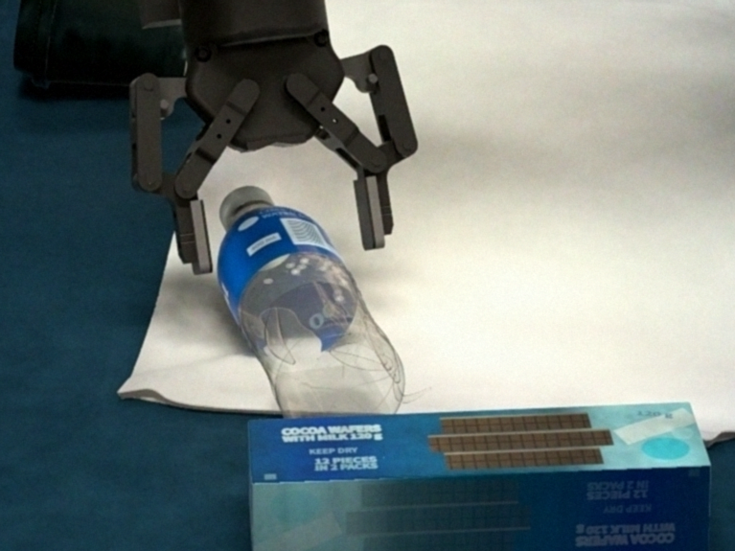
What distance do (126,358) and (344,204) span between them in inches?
7.66

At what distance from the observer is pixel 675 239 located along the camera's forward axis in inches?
53.48

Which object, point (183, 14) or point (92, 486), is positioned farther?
point (183, 14)

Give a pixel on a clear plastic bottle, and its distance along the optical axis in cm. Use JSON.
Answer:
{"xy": [265, 296], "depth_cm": 120.4}

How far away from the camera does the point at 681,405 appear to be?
3.706 feet

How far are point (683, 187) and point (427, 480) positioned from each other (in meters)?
0.39

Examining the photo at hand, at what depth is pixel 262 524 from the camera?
108.6 centimetres

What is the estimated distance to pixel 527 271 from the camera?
1326 millimetres

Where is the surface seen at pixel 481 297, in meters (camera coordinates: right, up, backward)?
(0.062, -0.012, -1.301)

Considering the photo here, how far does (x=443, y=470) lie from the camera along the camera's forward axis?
42.62 inches

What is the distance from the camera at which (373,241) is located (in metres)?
1.25

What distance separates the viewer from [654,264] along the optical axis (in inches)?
52.55

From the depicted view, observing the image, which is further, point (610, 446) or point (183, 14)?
point (183, 14)

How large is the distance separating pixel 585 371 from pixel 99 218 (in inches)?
12.39

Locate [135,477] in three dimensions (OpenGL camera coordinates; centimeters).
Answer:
(-11.2, -9.8, -116.3)

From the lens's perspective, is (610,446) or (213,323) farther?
(213,323)

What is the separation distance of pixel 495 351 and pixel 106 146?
33.0 cm

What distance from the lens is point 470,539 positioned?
1098 mm
